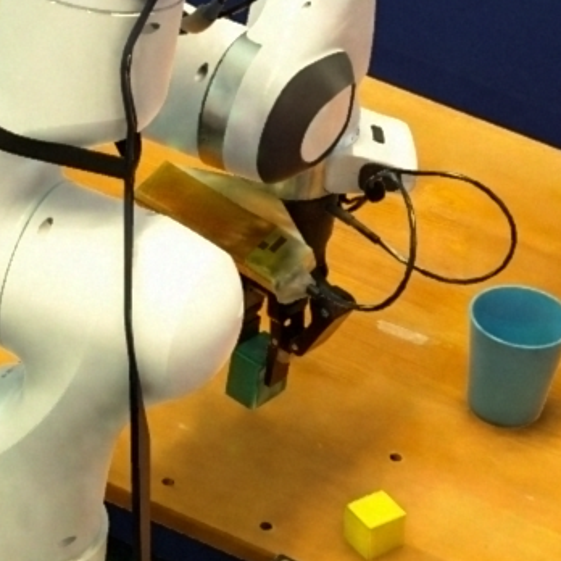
ok so the spot at (112, 436) and the spot at (558, 252), which one is further away from the camera in this shot
Answer in a sentence.
Of the pair the spot at (112, 436) and the spot at (558, 252), the one farther out is the spot at (558, 252).
Say the depth of the yellow box at (384, 524). [m] Answer in a sentence.
Measured from the camera, the yellow box at (384, 524) is 2.85 m away.
Estimate the distance that separates the yellow box at (384, 524) and the blue cup at (531, 329). [m] Answer in a sentence.
The estimated distance from the blue cup at (531, 329) to the yellow box at (384, 524) is 0.24 m.
For the log: distance between the spot at (245, 16) and the spot at (68, 120) (m)? Answer in a sentence.
The spot at (68, 120) lies at a distance from the spot at (245, 16) of about 1.29 m.
